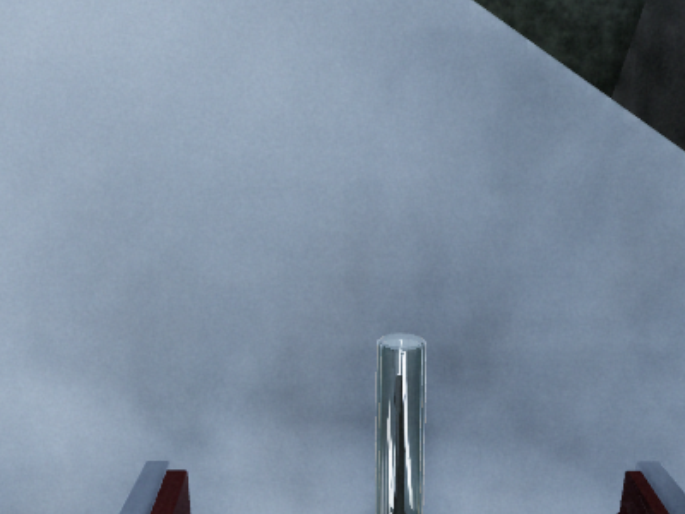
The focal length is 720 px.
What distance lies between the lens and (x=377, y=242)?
128mm

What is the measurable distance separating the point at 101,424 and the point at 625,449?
0.099 m

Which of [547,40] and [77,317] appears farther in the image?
[547,40]

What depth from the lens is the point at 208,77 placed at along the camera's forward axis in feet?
0.406

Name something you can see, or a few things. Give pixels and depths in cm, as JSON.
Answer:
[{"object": "glass vial", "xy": [394, 389], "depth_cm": 12.5}]

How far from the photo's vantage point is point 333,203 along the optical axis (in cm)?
12.7

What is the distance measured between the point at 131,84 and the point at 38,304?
0.147ft

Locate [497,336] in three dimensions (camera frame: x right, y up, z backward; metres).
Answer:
(0.028, -0.014, -0.131)

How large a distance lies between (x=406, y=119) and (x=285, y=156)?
2.2 centimetres

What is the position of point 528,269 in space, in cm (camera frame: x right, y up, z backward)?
(3.3, -0.2, -12.8)

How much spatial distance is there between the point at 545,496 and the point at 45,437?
0.096m

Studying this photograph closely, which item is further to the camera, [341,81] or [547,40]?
[547,40]

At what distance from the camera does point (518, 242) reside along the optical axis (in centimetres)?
12.7

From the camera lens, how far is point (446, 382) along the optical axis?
13.3cm

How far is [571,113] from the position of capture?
122 millimetres

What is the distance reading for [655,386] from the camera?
131 mm

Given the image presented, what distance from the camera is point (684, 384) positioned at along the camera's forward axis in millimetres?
131
